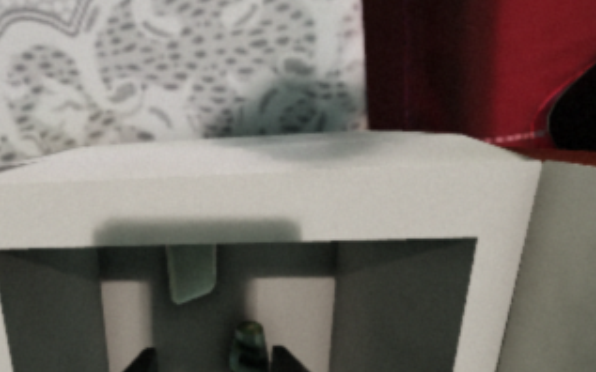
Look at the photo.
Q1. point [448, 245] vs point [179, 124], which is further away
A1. Probably point [179, 124].

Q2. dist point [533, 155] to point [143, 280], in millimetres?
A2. Around 151 mm, point to point.

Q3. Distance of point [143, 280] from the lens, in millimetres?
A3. Around 173 mm.

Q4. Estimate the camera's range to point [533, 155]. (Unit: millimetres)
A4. Around 165 mm.

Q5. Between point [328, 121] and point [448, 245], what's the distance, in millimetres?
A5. About 90 mm apart.

